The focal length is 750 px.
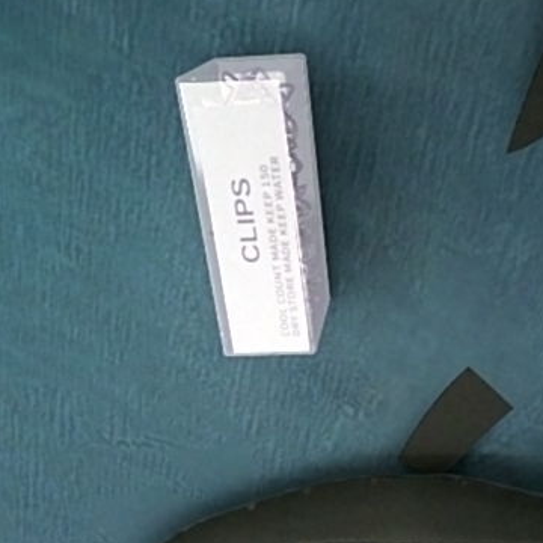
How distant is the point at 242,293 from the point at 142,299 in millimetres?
71

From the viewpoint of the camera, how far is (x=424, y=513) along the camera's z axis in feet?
0.915

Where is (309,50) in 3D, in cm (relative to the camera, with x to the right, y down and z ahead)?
(1.4, -7.1, 25.3)

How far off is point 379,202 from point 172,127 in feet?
0.248

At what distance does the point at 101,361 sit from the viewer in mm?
314

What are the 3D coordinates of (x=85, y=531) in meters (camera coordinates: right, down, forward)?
(-0.086, 0.122, 0.352)

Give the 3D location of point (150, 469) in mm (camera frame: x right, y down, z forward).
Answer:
(-53, 88, 332)

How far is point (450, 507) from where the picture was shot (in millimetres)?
278

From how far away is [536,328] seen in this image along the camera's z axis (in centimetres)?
27.4

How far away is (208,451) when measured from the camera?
0.322 metres

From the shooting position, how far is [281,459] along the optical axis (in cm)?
31.8

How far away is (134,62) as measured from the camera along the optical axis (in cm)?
26.6

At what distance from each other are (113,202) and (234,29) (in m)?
0.076

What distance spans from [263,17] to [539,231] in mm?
118

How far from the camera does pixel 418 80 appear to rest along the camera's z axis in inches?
9.83

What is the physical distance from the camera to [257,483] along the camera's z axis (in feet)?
1.065
